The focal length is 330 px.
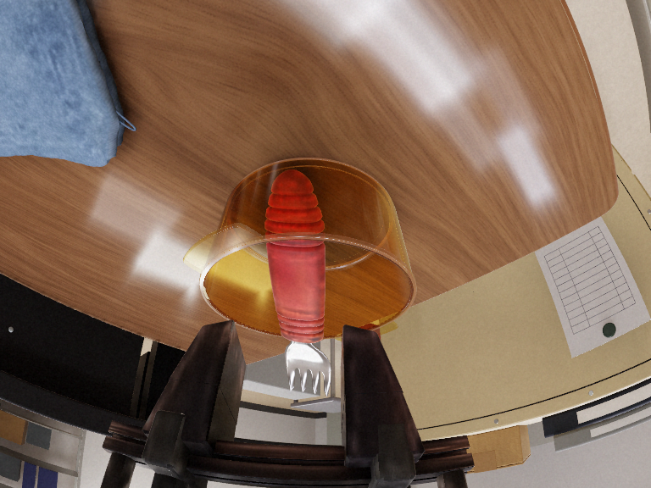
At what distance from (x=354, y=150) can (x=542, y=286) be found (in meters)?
0.543

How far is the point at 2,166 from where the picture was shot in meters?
0.112

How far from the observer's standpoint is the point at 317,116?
4.24 inches

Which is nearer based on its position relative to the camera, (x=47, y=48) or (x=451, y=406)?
(x=47, y=48)

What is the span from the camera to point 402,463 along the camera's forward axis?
0.061 meters

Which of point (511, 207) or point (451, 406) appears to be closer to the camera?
point (511, 207)

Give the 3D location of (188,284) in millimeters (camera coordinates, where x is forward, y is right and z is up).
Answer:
(202, -88, -26)

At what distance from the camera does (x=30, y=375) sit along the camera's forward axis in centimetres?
21.7

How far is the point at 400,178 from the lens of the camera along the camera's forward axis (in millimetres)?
131

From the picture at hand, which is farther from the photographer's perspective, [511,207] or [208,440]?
[511,207]

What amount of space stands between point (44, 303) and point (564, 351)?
70.9 centimetres

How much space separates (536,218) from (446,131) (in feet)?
0.261

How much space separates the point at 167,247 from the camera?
0.556 ft

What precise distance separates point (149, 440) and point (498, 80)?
0.146 m

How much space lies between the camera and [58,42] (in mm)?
65

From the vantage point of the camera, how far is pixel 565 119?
3.95 inches

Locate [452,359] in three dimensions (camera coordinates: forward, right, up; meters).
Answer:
(0.577, 0.240, -0.220)
